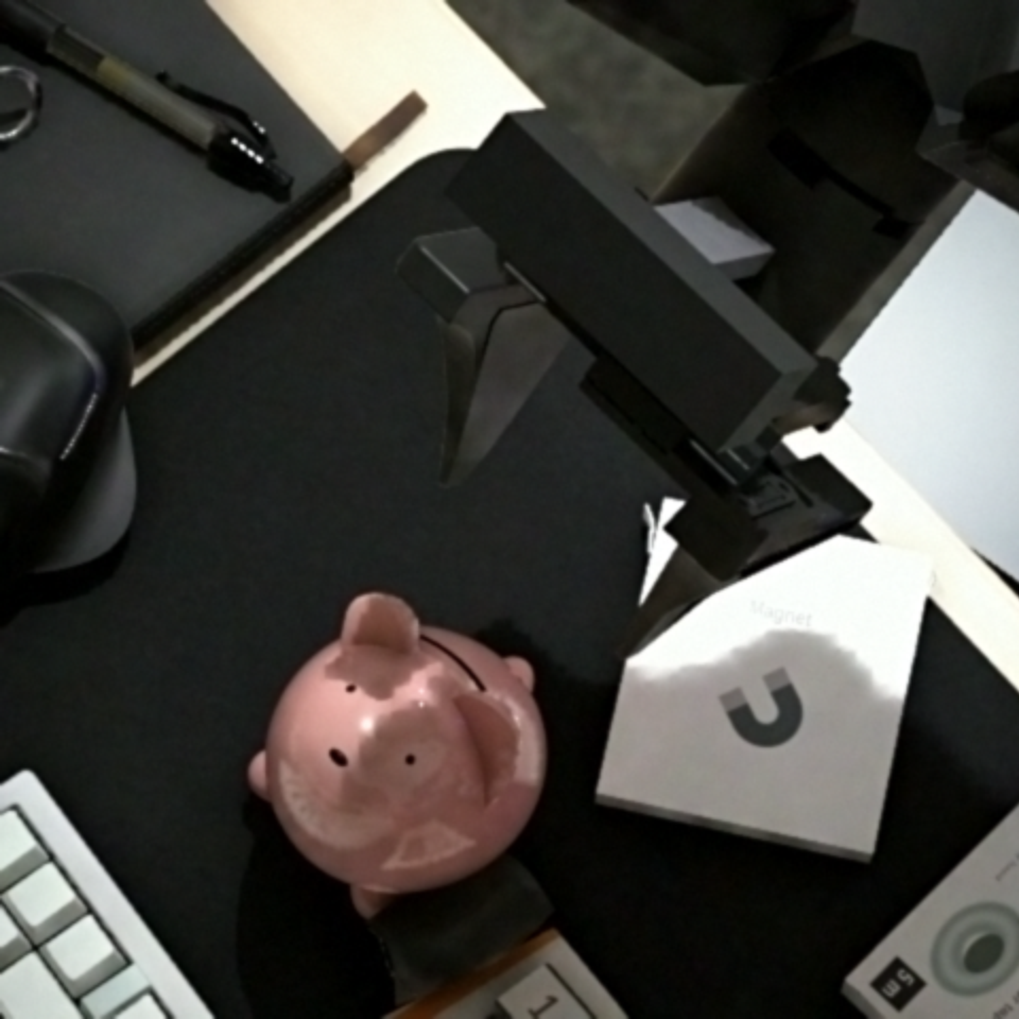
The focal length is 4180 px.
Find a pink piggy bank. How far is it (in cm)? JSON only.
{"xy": [340, 769], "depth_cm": 112.6}
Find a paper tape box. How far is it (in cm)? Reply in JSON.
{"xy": [988, 937], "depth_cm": 120.8}
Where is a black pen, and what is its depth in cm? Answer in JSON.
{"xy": [45, 37], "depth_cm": 127.7}
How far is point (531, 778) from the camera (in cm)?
118.4
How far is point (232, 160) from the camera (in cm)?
127.0
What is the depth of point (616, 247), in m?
0.963
